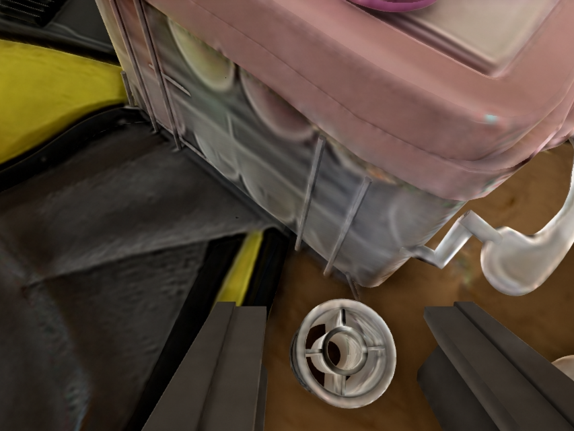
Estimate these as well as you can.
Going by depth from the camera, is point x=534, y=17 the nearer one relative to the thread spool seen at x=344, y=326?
yes
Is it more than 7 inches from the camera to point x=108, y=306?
no
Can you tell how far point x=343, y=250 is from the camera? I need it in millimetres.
100 millimetres
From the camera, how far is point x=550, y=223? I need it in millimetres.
75 millimetres
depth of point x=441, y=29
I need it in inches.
2.2 inches
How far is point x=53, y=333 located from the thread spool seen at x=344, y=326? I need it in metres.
0.090 metres
